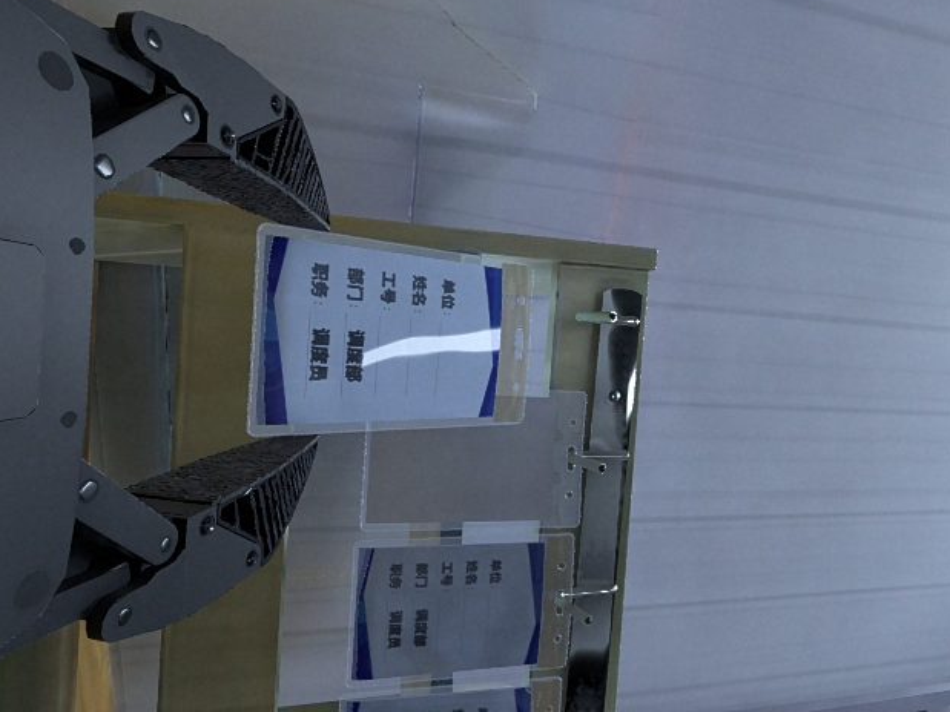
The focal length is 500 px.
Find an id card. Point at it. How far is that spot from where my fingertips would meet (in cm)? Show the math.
Where the fingertips would meet: pixel (324, 333), depth: about 20.0 cm
Id card: pixel (428, 625), depth: about 25.8 cm
Ahead = object depth - fingertip depth = 25.8 - 20.0 = 5.8 cm
Right of the fingertips: about 3.4 cm
Down from the fingertips: about 14.8 cm
Straight-line distance = sqrt(ahead^2 + right^2 + down^2) = sqrt(5.8^2 + 3.4^2 + 14.8^2) = 16.3 cm
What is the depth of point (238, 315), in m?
0.248
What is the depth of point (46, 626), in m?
0.087
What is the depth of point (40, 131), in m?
0.063
